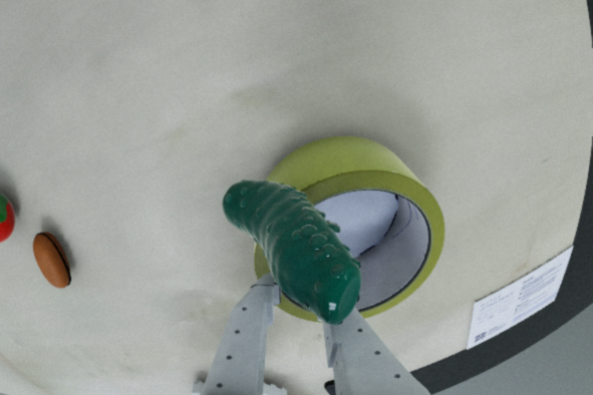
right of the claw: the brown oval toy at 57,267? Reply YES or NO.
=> NO
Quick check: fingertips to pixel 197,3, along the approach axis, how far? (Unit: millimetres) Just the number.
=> 68
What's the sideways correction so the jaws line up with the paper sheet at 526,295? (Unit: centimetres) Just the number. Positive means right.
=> +27.7
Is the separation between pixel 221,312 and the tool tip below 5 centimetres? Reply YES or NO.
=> NO
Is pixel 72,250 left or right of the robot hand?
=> left
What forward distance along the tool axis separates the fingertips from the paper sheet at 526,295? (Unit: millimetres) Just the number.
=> 64
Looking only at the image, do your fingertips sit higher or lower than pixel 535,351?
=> higher
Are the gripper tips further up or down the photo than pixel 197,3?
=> down
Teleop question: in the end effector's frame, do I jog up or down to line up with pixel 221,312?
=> down
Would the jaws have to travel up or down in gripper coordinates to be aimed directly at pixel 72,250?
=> down
